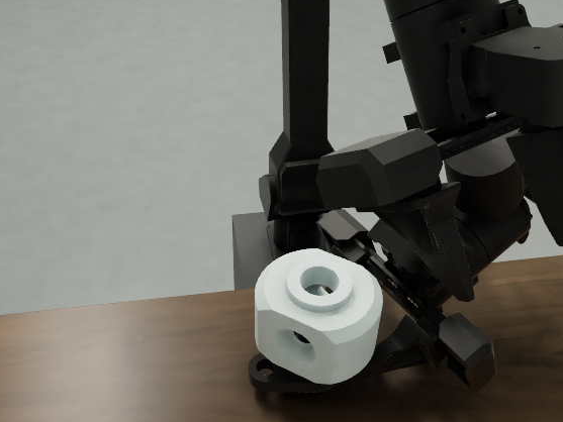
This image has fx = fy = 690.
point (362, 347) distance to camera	49.7 cm.
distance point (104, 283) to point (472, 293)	138.4 cm.
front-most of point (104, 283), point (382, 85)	Point (104, 283).
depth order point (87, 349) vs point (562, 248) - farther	Point (562, 248).
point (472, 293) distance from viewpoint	37.7 cm.
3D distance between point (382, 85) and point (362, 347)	193.9 cm.
